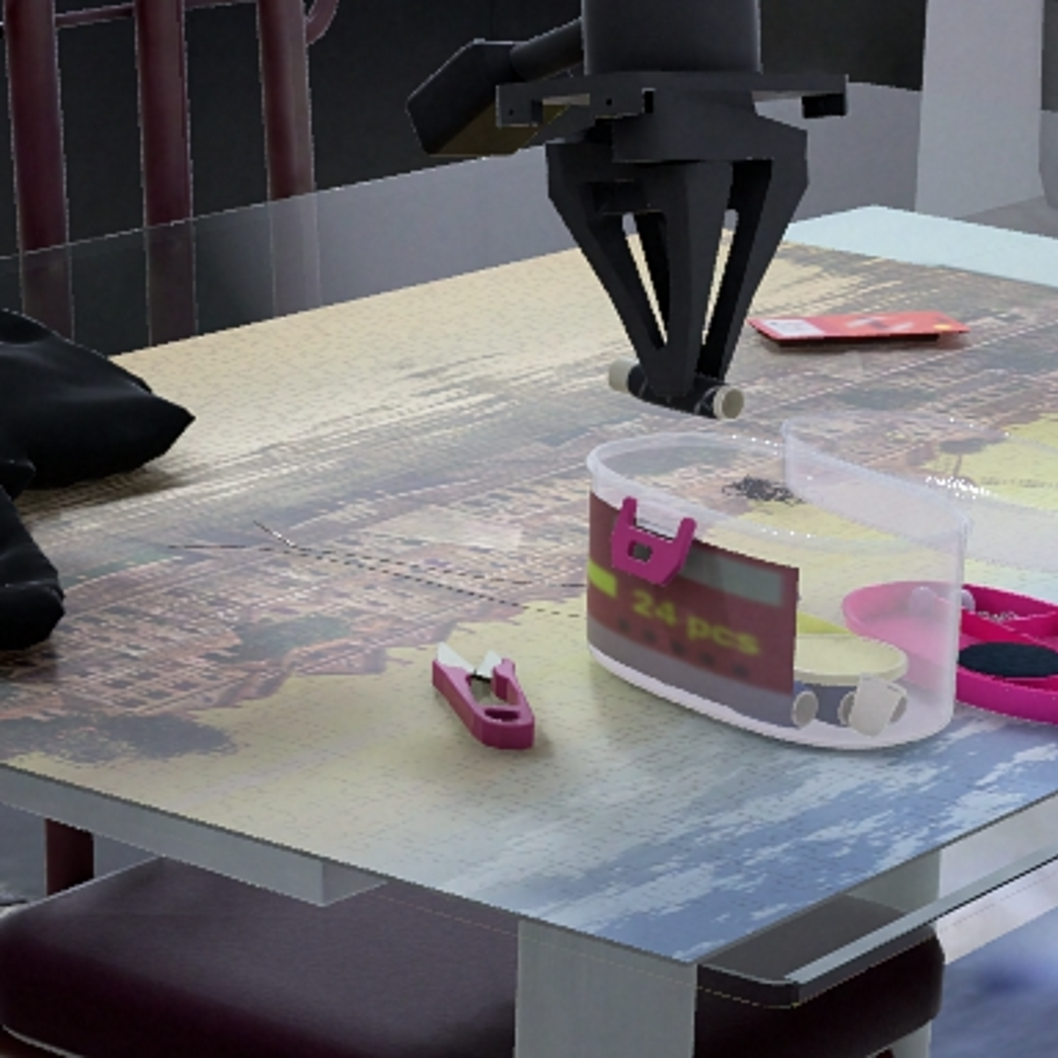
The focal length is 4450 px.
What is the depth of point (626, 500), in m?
1.415
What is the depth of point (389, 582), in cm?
155.0
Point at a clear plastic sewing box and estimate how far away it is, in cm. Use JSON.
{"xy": [830, 519], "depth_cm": 146.7}
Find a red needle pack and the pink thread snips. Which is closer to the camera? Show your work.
Red needle pack: pixel (822, 326), depth ≈ 194.9 cm
Pink thread snips: pixel (494, 728), depth ≈ 137.0 cm
Comparison: 137.0 < 194.9
Closer to the camera: pink thread snips
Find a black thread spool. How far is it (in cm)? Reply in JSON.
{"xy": [717, 398], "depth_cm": 142.2}
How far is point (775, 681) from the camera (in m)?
1.386
